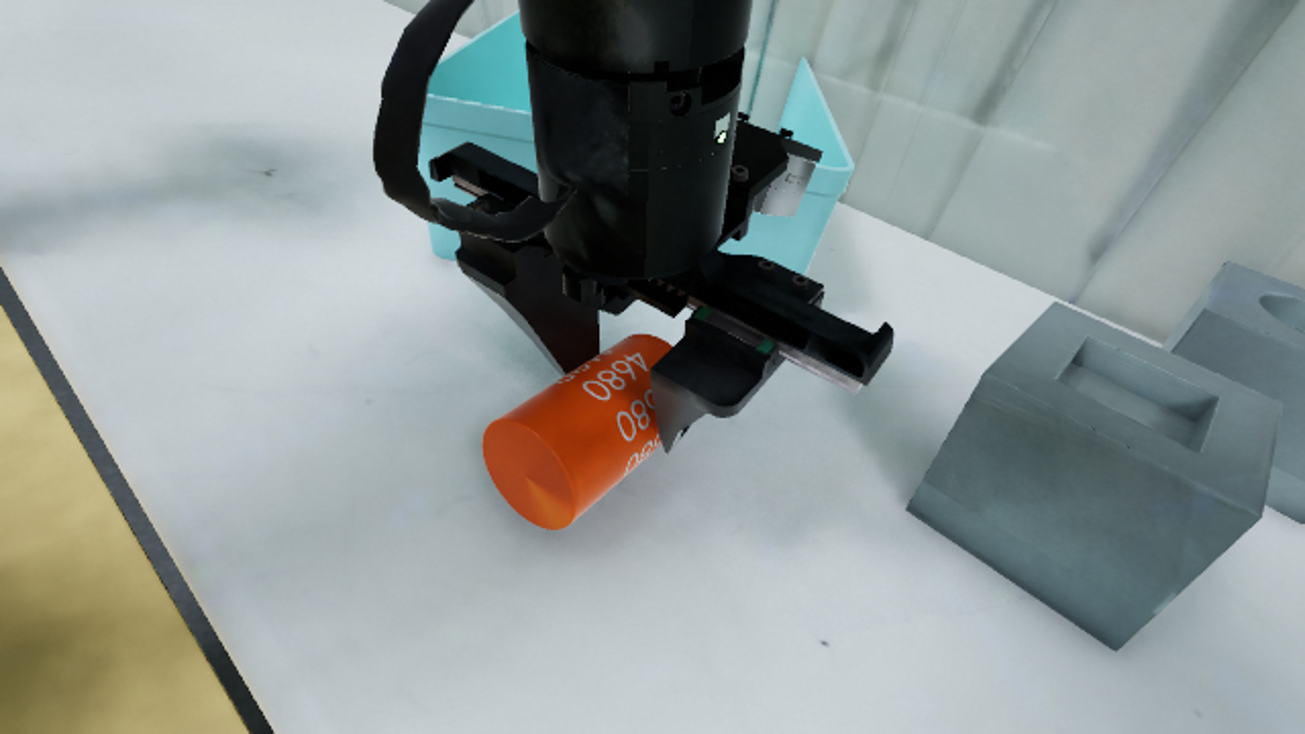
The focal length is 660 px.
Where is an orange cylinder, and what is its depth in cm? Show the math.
Location: (576, 414)
Edge pixels: (560, 379), (623, 478)
Size in pixels = √((623 − 560)² + (478 − 379)²) = 117 px
Real size ≈ 4.4 cm
Distance = focal length × real size / size in pixels = 660 × 4.4 / 117 = 24.8 cm
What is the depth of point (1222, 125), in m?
0.399
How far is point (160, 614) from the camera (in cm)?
23.6
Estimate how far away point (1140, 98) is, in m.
0.420
